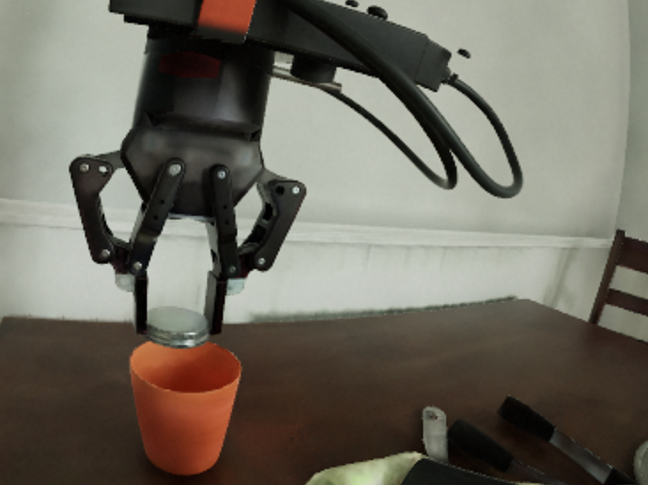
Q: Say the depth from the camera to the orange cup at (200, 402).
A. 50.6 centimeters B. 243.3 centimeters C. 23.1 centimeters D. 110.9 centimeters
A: C.
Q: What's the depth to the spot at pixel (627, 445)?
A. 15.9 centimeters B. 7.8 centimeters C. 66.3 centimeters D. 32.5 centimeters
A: D.
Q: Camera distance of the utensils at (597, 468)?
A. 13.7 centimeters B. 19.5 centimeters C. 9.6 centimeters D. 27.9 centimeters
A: D.
